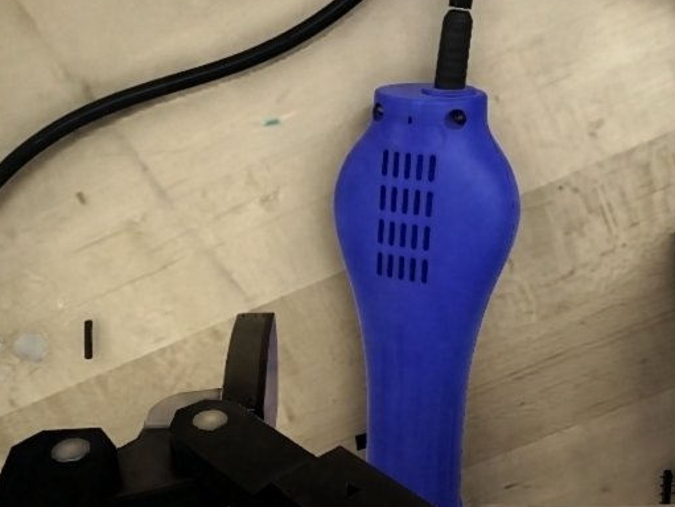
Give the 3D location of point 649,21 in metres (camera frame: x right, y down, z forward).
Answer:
(0.096, -0.071, 0.244)

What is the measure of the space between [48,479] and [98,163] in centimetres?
16.9

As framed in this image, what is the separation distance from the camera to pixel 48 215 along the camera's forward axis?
0.26 metres

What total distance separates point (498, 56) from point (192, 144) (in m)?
0.10

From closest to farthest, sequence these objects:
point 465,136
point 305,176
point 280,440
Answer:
point 280,440 < point 465,136 < point 305,176

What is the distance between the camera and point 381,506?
0.09m

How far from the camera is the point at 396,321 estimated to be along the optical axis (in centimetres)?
23.8

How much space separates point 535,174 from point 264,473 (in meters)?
0.18

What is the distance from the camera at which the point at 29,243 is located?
265 millimetres

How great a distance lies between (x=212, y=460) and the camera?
4.15 inches

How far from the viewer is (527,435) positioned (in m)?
0.29

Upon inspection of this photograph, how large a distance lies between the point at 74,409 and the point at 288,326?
8.4 cm

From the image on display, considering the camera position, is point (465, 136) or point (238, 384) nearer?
point (238, 384)

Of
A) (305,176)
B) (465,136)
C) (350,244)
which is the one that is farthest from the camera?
(305,176)

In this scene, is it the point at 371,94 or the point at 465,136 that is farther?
the point at 371,94

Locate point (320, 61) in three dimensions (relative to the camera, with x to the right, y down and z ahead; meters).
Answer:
(-0.005, -0.060, 0.247)

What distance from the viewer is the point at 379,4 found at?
9.49 inches

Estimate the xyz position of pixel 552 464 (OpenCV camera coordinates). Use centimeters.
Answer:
(8.2, 8.0, 30.0)

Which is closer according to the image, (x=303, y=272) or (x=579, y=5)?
(x=579, y=5)

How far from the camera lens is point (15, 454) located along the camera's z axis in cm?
10.7

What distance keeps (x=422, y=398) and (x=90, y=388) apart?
121 mm

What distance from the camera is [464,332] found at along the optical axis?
0.24 m
